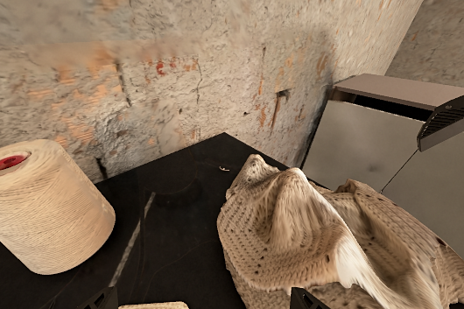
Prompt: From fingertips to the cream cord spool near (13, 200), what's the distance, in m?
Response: Around 0.224m

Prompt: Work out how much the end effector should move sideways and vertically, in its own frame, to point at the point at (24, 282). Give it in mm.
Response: Left: 262mm, down: 145mm

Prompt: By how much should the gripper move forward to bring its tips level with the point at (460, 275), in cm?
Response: Around 12.9cm

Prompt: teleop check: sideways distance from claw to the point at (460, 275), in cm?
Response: Right: 31.6cm

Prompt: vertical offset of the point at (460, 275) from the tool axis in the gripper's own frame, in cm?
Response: Down: 10.7cm

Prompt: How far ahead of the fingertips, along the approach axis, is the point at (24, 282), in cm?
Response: Around 15.7cm

